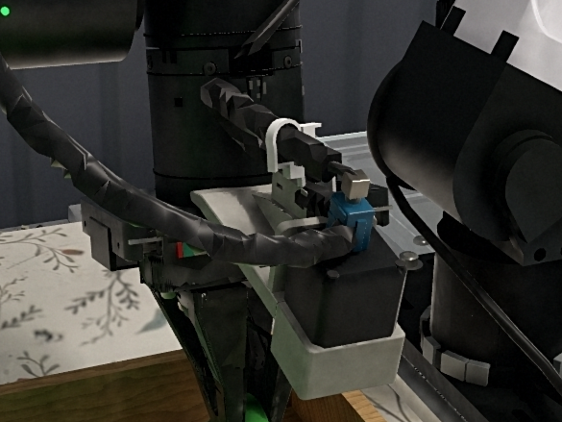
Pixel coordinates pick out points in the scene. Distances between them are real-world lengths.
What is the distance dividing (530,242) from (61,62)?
20.5cm

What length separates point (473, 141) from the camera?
49.7cm

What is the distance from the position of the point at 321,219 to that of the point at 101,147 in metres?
0.445

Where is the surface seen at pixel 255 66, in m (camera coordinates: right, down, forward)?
(-0.009, -0.051, 0.455)

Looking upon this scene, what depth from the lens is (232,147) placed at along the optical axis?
446 millimetres

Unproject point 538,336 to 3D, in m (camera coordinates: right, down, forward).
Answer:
(0.111, 0.054, 0.554)

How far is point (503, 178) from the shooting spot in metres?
0.495

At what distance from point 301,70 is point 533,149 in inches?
3.87

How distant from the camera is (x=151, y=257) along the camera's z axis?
0.438 m

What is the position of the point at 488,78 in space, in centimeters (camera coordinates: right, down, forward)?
(8.1, -5.2, 49.6)

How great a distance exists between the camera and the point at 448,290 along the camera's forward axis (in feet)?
1.835

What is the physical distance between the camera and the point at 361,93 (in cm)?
88.2

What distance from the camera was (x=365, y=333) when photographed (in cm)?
38.8

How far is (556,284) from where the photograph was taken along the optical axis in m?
0.547

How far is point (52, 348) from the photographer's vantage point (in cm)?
61.5

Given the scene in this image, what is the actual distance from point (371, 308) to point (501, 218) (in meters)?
0.146

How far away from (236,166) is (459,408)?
0.175 m
